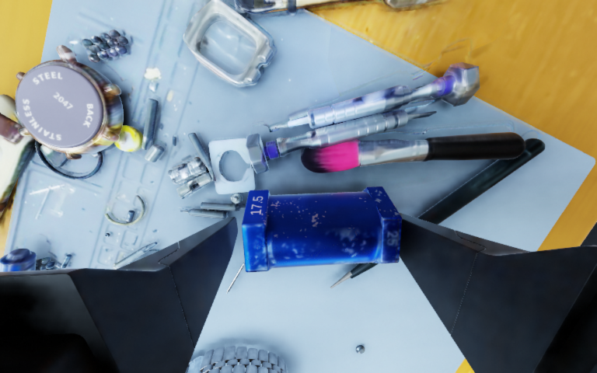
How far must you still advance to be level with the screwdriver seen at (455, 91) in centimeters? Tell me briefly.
Around 1.1 cm to go.
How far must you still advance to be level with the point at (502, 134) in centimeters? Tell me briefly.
Around 0.7 cm to go.
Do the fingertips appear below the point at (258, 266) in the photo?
No.
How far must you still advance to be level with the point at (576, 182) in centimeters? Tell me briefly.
Around 1.6 cm to go.
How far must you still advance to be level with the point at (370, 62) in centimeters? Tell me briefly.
Around 2.5 cm to go.
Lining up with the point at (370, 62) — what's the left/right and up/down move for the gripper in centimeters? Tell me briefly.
That's 3.5 cm to the right and 8.8 cm up.
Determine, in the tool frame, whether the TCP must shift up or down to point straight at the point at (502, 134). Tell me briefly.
Go up.
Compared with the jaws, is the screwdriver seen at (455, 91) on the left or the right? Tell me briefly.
For the screwdriver seen at (455, 91), it's right.
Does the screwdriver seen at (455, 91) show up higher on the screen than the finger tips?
Yes.
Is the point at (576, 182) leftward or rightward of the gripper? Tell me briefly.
My answer: right.
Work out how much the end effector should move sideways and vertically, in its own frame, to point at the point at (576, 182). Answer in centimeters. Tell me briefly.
Go 18.0 cm to the right and 1.8 cm up.
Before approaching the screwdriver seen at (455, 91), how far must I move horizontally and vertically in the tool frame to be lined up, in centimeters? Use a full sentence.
Move the gripper 7.7 cm to the right and 7.2 cm up.
